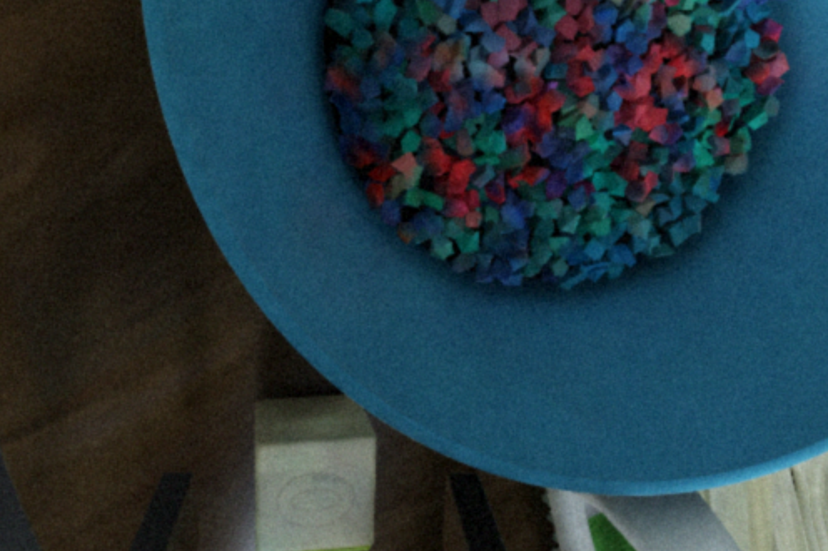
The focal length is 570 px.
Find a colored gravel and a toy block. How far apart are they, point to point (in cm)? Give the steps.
Colored gravel: pixel (630, 70), depth ~ 13.7 cm
Toy block: pixel (331, 446), depth ~ 13.3 cm
Gap across the image ~ 11.5 cm
Depth gap = 13.7 - 13.3 = 0.4 cm
Straight-line distance = sqrt(gap across the image**2 + depth gap**2) = sqrt(11.5**2 + 0.4**2) = 11.5 cm
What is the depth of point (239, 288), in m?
0.154
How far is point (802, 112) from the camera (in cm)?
14.3
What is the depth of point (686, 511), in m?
0.116
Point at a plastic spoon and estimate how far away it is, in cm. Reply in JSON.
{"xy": [813, 496], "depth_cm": 18.3}
